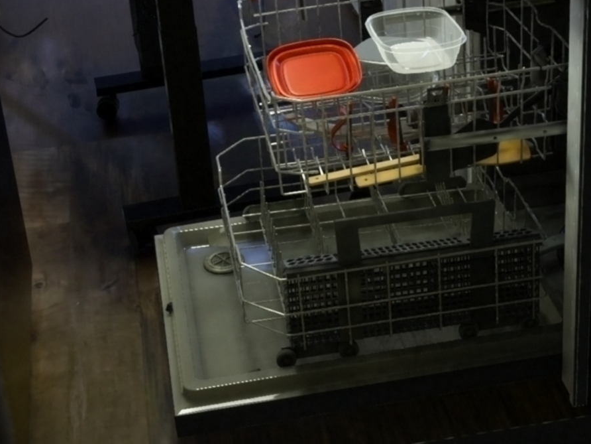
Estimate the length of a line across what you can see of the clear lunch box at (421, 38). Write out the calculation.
Real span: about 15.7 cm
Edges: (376, 44), (465, 34)
Apparent span = sqrt((465 - 376)^2 + (44 - 34)^2) = 90 px
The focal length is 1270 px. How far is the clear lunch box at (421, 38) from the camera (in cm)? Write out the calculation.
Distance from the camera = focal length * real span / apparent span = 1270 * 15.7 / 90 = 221.5 cm
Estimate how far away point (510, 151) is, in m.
2.156
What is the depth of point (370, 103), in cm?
359.0
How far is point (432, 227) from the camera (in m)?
2.685
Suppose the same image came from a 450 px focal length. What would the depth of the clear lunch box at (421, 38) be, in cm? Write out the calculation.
Distance from the camera = focal length * real span / apparent span = 450 * 15.7 / 90 = 78.5 cm
